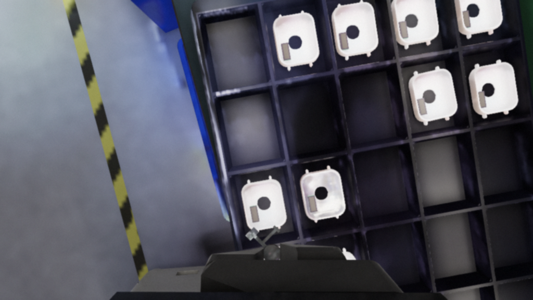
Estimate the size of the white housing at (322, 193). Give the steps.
Real span ≈ 4.6 cm
Endpoints: (318, 170), (327, 218)
Span in pixels = √((327 − 318)² + (218 − 170)²) = 49 px
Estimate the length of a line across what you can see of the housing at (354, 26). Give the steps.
Real span ≈ 4.7 cm
Endpoints: (351, 4), (358, 54)
Span in pixels = √((358 − 351)² + (54 − 4)²) = 50 px
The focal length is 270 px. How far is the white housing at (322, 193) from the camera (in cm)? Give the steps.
Depth = focal length × real span / span in pixels = 270 × 4.6 / 49 = 25.3 cm
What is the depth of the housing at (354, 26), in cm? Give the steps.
Depth = focal length × real span / span in pixels = 270 × 4.7 / 50 = 25.4 cm
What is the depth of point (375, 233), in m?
0.263
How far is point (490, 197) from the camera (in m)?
0.259
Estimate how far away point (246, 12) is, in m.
0.248
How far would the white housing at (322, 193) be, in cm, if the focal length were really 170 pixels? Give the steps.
Depth = focal length × real span / span in pixels = 170 × 4.6 / 49 = 16.0 cm
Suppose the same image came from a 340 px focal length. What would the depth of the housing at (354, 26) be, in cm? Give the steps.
Depth = focal length × real span / span in pixels = 340 × 4.7 / 50 = 32.0 cm
